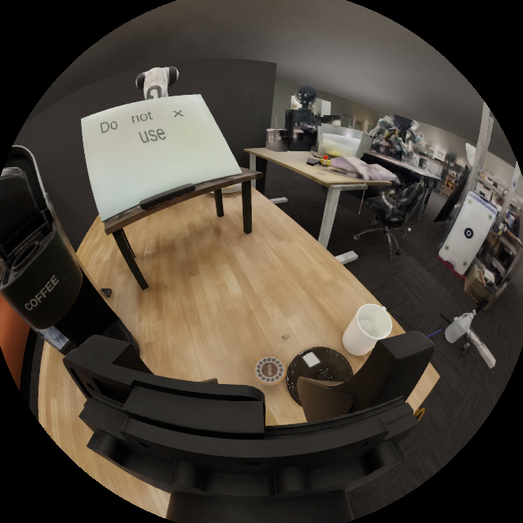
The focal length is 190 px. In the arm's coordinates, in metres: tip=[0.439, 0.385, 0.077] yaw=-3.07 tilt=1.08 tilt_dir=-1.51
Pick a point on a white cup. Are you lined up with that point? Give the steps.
White cup: pixel (371, 330)
Going straight down, the gripper lands at: (258, 402)
Error right in the image ≈ 0.231 m
Error up in the image ≈ 0.107 m
Image right, in the arm's axes = (cos(yaw), sin(yaw)) = (cos(-3.07), sin(-3.07)) = (-0.997, -0.072)
Image up, in the arm's axes = (-sin(yaw), cos(yaw)) = (0.072, -0.997)
Move = error right × image right + error up × image up = 0.231 × (-0.997, -0.072) + 0.107 × (0.072, -0.997) = (-0.223, -0.123) m
Goal = tip + move = (0.439, 0.385) + (-0.223, -0.123) = (0.216, 0.262) m
Length of the move = √((-0.223)² + (-0.123)²) = 0.255 m
Lined up (within 0.02 m)? 0.255 ≥ 0.02, so no
